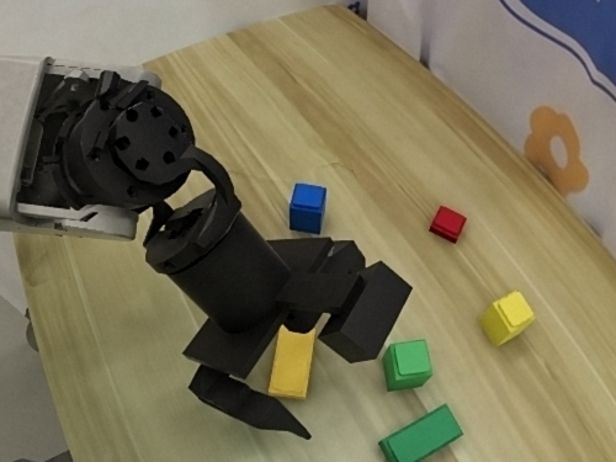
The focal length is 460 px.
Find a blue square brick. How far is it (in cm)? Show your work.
Position in the image: (308, 214)
Edge pixels: (289, 205), (325, 211)
Size in pixels = √((325 − 289)² + (211 − 205)²) = 36 px
Actual size ≈ 3.5 cm
Distance = focal length × actual size / size in pixels = 460 × 3.5 / 36 = 44.7 cm
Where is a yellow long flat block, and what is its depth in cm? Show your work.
Position in the image: (283, 375)
Edge pixels: (274, 359), (310, 364)
Size in pixels = √((310 − 274)² + (364 − 359)²) = 36 px
Actual size ≈ 3.1 cm
Distance = focal length × actual size / size in pixels = 460 × 3.1 / 36 = 39.6 cm
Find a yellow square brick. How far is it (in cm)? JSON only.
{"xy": [513, 314], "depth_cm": 35.8}
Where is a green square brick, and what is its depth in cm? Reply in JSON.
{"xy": [413, 367], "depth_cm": 34.5}
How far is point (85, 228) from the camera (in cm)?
21.9
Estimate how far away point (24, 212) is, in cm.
21.4
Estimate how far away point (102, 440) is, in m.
0.376
